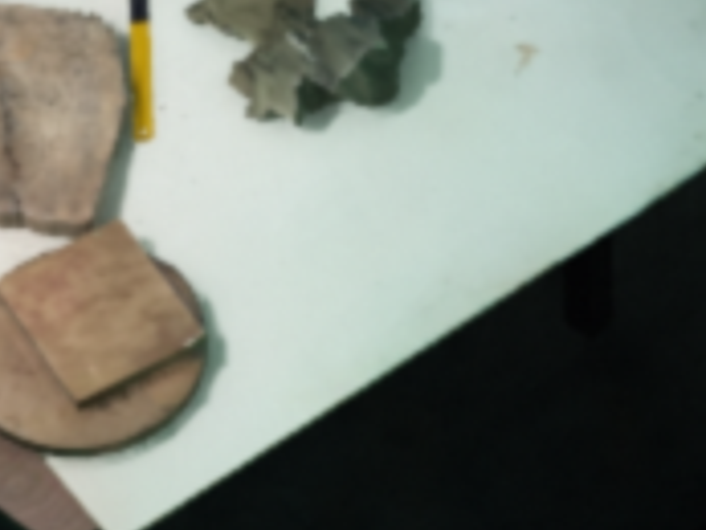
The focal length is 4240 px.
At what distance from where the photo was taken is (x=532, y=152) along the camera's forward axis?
4670 mm

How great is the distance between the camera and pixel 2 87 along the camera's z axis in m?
4.733

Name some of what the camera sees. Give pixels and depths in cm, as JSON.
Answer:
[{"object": "round wooden board", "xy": [42, 421], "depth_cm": 447.6}, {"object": "olive green cloth", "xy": [299, 55], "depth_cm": 466.8}, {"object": "rectangular wooden block", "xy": [124, 328], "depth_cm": 451.7}]

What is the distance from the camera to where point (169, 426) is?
14.733 feet

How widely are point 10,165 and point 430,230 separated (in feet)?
1.545

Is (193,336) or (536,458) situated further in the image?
(536,458)

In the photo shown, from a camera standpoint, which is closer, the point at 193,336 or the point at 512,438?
the point at 193,336

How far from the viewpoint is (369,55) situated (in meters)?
4.670

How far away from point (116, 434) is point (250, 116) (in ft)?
1.475

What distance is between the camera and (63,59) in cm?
475.1

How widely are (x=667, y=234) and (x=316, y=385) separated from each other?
105.4cm

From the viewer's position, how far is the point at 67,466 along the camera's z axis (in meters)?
4.469

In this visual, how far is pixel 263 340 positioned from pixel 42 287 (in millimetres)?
244

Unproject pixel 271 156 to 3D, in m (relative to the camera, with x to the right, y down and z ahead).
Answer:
(-0.090, -0.120, 4.690)

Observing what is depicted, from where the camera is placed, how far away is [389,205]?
464.0cm

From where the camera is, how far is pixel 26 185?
4.647 m

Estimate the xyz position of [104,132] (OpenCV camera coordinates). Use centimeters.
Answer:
(-27.5, -14.7, 468.1)
